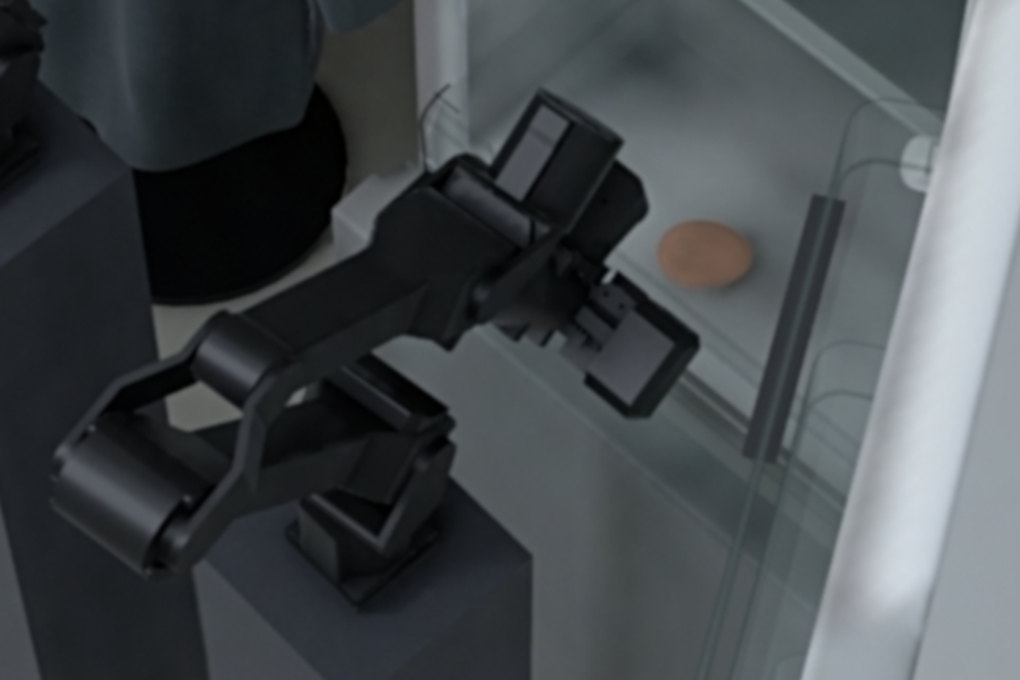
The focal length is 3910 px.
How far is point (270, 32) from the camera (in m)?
2.963
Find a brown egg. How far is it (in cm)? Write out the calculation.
Pixel: (710, 257)
Edge pixels: (657, 254), (751, 254)
Span in the image = 751 − 657 = 94 px
True span ≈ 5.9 cm
Distance from the camera = focal length × true span / span in the image = 3910 × 5.9 / 94 = 245.4 cm
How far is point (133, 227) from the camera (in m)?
2.455
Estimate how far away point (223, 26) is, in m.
2.909
